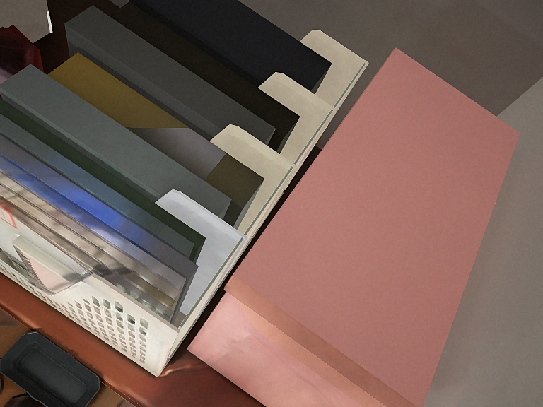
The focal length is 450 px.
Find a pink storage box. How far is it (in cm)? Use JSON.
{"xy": [402, 203], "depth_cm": 36.4}
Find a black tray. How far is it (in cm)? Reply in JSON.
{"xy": [54, 370], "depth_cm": 53.2}
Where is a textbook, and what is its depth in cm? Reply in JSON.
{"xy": [151, 245], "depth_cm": 34.0}
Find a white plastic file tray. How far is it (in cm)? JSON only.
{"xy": [308, 127], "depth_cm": 44.4}
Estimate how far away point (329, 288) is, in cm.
31.2
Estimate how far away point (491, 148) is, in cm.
42.5
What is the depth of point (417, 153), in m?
0.39
